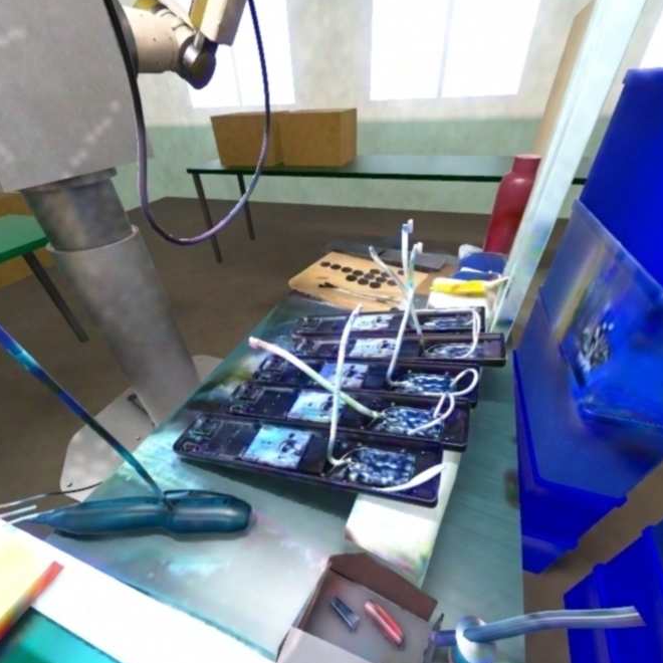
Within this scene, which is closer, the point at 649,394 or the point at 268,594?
the point at 268,594

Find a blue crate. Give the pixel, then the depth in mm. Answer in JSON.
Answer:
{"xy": [618, 337], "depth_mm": 510}

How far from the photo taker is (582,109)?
0.40m

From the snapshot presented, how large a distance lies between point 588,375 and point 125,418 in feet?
3.95

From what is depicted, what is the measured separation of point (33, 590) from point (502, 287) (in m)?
0.77

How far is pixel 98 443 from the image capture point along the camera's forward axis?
0.92 metres

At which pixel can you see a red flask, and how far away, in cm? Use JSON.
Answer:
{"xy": [513, 204], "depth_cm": 77.3}

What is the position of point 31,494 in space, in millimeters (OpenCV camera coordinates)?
(-1144, 628, 1194)

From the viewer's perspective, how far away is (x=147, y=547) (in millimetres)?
368

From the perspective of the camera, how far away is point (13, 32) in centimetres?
42.8

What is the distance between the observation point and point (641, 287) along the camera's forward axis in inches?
18.55

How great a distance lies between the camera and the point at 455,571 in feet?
1.10

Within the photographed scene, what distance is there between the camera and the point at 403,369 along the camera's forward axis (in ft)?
1.66

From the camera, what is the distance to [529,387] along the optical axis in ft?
2.80

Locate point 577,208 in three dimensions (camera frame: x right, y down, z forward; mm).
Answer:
(565, -279, 757)

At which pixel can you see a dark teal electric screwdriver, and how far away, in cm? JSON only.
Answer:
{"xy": [236, 514], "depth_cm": 36.3}

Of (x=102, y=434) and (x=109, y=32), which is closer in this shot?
(x=102, y=434)

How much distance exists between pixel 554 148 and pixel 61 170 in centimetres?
72.8

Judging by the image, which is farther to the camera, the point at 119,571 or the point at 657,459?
the point at 657,459

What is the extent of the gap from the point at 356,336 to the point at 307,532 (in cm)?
34.0

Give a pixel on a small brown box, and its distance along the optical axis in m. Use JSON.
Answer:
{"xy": [339, 662], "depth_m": 0.249}
